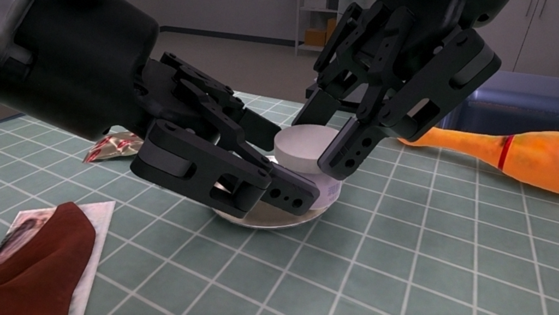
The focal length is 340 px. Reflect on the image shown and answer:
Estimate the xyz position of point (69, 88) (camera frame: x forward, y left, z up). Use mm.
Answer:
(150, 92, 30)

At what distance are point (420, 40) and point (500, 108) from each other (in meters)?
0.551

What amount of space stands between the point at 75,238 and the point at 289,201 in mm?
212

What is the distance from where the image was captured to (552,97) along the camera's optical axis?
1.996 feet

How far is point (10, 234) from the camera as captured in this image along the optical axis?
313mm

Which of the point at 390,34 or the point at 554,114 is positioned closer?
the point at 390,34

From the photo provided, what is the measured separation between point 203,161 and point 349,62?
0.460 feet

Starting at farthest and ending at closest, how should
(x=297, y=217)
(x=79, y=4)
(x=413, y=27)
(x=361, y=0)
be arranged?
(x=361, y=0), (x=297, y=217), (x=413, y=27), (x=79, y=4)

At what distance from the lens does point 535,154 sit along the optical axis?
1.241 feet

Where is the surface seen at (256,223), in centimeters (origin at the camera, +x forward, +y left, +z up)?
(33.1, 2.2, -6.4)

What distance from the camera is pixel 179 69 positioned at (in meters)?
0.204

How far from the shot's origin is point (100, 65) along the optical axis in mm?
151

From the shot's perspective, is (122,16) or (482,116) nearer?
(122,16)

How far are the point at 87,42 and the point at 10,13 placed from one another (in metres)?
0.027

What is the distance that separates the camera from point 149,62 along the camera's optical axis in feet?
0.669

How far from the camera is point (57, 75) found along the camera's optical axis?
0.146m

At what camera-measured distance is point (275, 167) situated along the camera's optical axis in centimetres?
18.8
